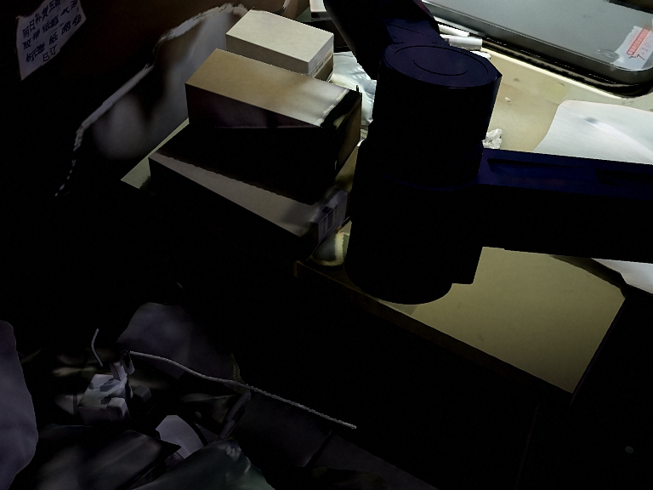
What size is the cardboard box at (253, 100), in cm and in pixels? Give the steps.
Real size ≈ 21.9 cm
Edge pixels: (188, 79), (360, 137)
Apparent size = √((360 − 188)² + (137 − 79)²) = 182 px
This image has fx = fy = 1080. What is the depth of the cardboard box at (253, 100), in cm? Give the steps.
Depth = focal length × real size / apparent size = 1080 × 21.9 / 182 = 130.0 cm
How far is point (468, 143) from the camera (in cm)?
64.6
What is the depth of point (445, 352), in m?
1.224
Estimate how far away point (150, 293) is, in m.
1.510
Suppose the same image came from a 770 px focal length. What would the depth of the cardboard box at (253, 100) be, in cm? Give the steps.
Depth = focal length × real size / apparent size = 770 × 21.9 / 182 = 92.7 cm
